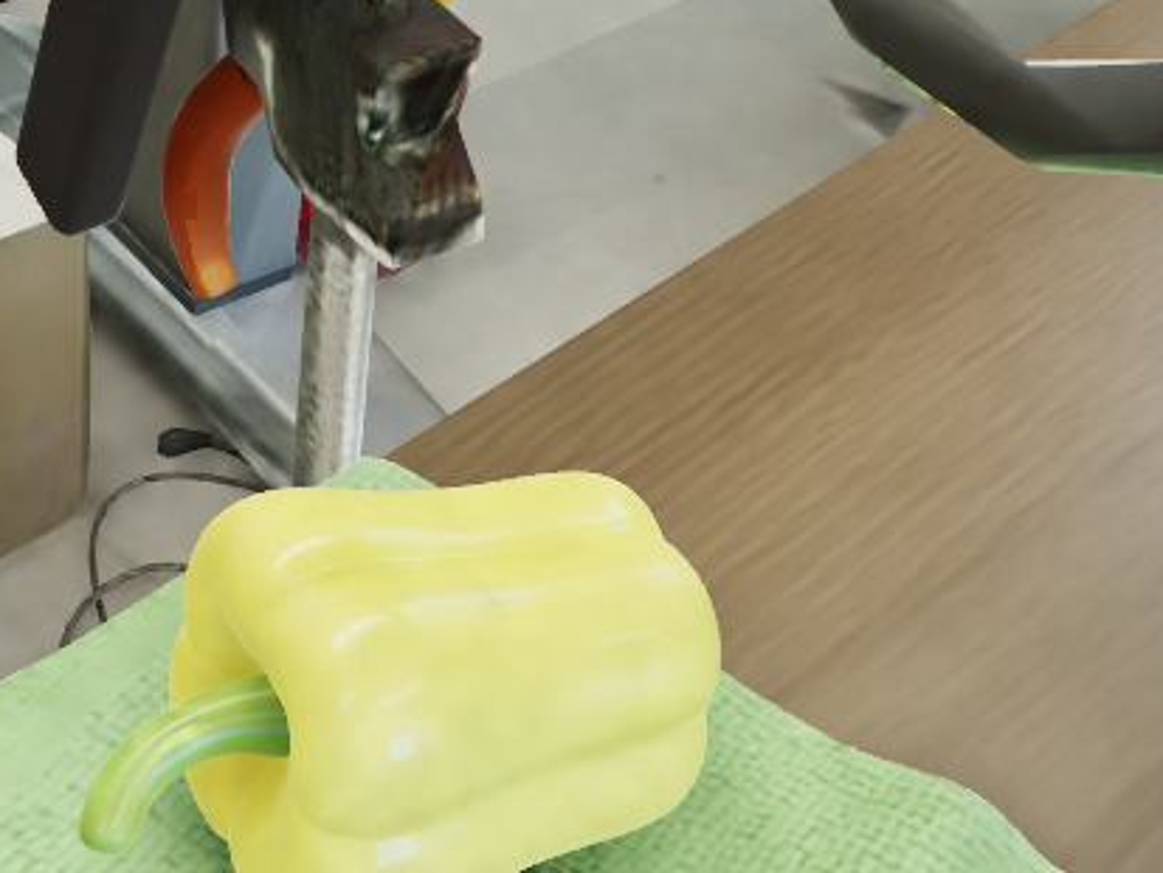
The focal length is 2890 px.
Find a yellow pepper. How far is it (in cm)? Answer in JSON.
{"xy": [406, 623], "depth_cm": 30.6}
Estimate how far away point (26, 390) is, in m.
1.261
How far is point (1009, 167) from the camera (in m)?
0.475
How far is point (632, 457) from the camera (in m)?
0.405
